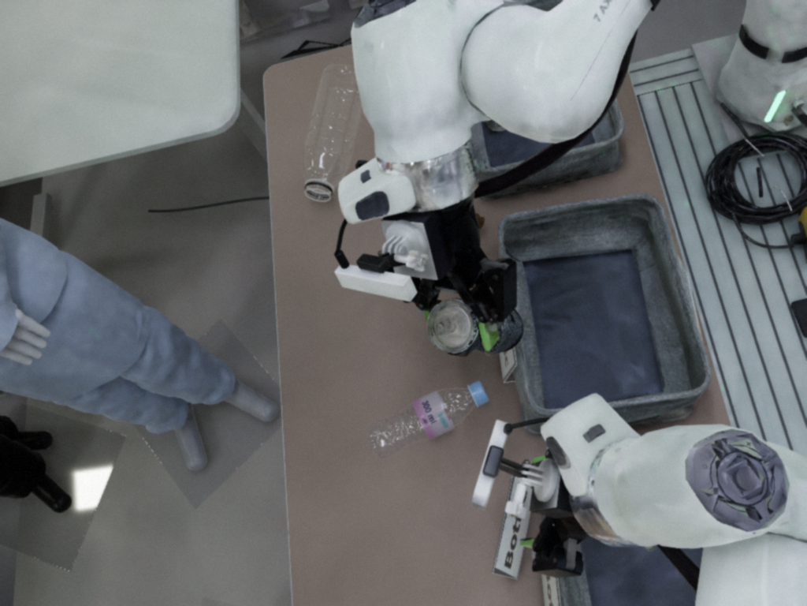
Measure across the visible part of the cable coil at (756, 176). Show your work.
Physical size ≈ 14.9 cm
Endpoints: (756, 134), (756, 225)
Apparent size = 225 - 134 = 91 px
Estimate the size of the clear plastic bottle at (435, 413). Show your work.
Physical size ≈ 15.2 cm
Endpoints: (369, 445), (473, 396)
Apparent size = sqrt((473 - 369)^2 + (445 - 396)^2) = 115 px
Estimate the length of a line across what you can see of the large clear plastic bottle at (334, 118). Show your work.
Physical size ≈ 22.4 cm
Endpoints: (316, 201), (347, 64)
Apparent size = sqrt((347 - 316)^2 + (201 - 64)^2) = 140 px
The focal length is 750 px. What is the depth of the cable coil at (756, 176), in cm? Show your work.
Depth = focal length * physical size / apparent size = 750 * 14.9 / 91 = 122.8 cm
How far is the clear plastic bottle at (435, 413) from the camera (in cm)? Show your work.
Depth = focal length * physical size / apparent size = 750 * 15.2 / 115 = 99.1 cm
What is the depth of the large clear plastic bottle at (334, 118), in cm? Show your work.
Depth = focal length * physical size / apparent size = 750 * 22.4 / 140 = 120.0 cm
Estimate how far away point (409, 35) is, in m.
0.586
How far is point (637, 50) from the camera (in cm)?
216.6
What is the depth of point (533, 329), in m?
1.029
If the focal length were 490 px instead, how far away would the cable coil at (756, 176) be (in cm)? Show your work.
Depth = focal length * physical size / apparent size = 490 * 14.9 / 91 = 80.2 cm
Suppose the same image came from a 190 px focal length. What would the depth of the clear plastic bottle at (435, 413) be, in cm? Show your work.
Depth = focal length * physical size / apparent size = 190 * 15.2 / 115 = 25.1 cm
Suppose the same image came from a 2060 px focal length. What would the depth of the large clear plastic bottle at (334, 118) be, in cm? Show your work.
Depth = focal length * physical size / apparent size = 2060 * 22.4 / 140 = 329.6 cm
